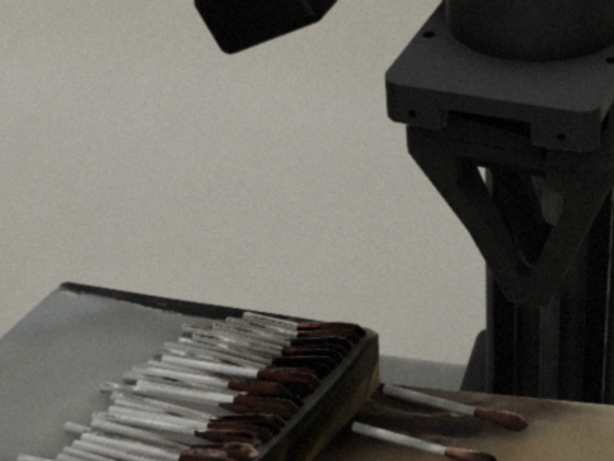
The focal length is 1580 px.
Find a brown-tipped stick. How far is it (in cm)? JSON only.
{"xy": [498, 416], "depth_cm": 57.0}
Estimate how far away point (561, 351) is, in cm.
119.5
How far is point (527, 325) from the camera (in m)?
1.187
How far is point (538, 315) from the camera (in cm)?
117.9
